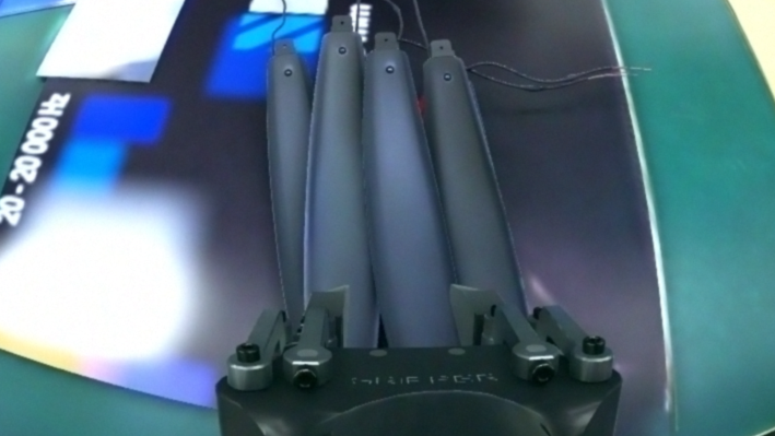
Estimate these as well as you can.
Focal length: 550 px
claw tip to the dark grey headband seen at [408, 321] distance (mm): 34
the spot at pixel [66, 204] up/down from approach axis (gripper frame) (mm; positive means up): 20
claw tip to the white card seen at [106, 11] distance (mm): 361
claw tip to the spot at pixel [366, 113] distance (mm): 120
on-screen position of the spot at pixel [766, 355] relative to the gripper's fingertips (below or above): below
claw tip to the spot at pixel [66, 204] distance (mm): 241
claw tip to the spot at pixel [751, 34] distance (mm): 434
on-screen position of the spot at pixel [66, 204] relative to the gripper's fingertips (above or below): above
